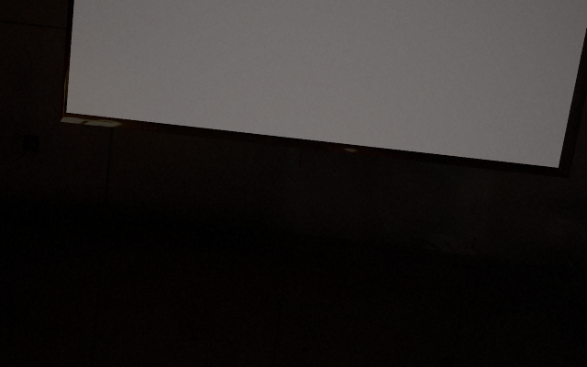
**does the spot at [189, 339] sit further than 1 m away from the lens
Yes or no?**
yes

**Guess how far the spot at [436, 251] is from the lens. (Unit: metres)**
The depth is 2.79 m.

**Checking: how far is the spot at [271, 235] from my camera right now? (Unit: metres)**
About 2.76 m from the camera.

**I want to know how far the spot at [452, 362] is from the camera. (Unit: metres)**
2.89 m.

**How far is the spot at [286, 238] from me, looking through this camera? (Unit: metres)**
2.76 m.

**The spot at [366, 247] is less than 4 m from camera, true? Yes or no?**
yes

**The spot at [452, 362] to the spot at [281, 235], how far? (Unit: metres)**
approx 0.58 m

